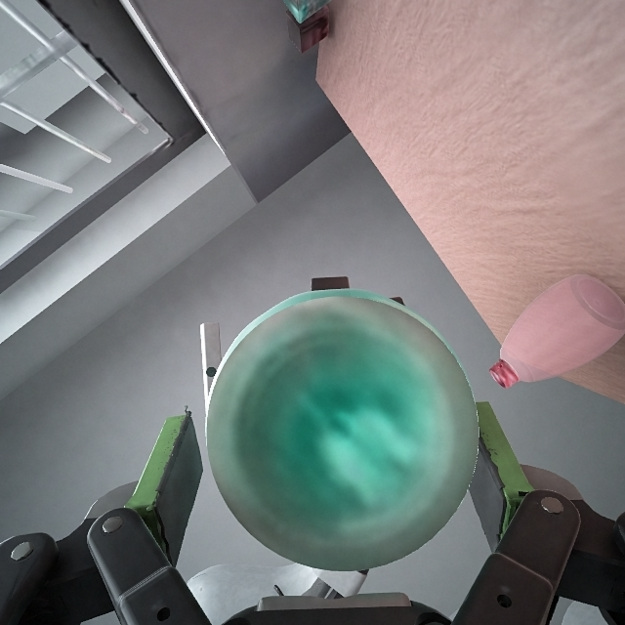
The window at x=137, y=68 has a depth from the camera of 732 mm.
The range from the camera to the teal empty bottle at x=305, y=416 is 123 mm.
From the window at x=137, y=68 to the teal empty bottle at x=305, y=416 it is 791 mm.
Weighing the surface at x=527, y=60 against the surface at x=341, y=521 for camera distance, the nearer is the surface at x=341, y=521.
The surface at x=341, y=521 and the surface at x=550, y=73 are 358 mm apart.
The camera sees the surface at x=104, y=210 at a depth of 1165 mm.
Depth comparison of the surface at x=550, y=73 and the surface at x=163, y=543: the farther is the surface at x=550, y=73.
